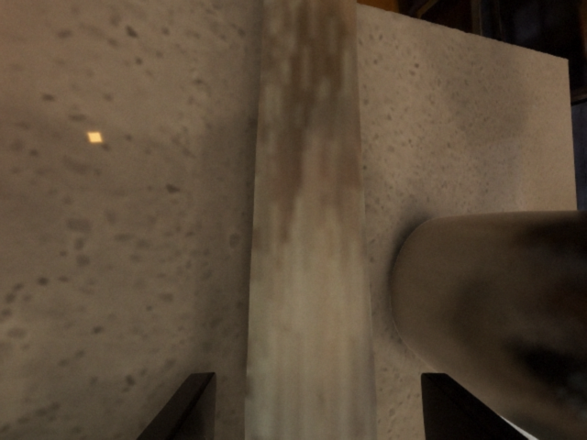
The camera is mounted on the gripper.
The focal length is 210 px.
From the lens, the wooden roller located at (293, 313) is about 50mm away.
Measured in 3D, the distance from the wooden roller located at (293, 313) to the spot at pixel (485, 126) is 192mm.
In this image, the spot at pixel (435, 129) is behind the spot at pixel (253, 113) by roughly 47mm.
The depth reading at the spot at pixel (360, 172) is 58mm.
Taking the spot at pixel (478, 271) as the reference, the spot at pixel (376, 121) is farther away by 31mm.
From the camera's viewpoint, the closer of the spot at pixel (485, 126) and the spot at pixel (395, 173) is the spot at pixel (395, 173).
